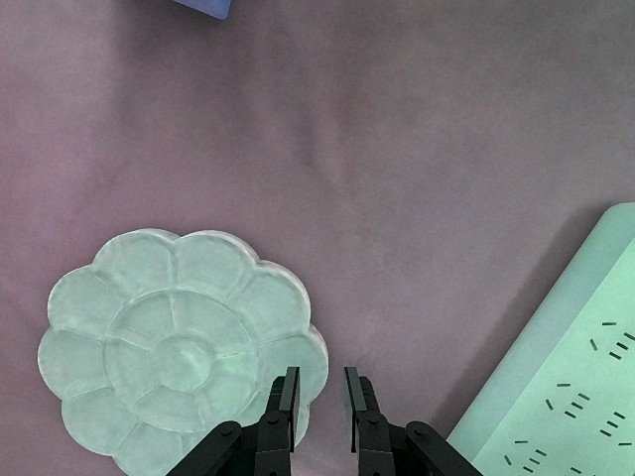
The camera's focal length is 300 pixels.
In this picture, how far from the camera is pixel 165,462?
205 millimetres
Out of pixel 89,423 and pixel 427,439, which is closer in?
pixel 427,439
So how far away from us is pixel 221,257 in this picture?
183 millimetres
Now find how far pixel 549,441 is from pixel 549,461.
13 millimetres
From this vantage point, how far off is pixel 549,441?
178 millimetres
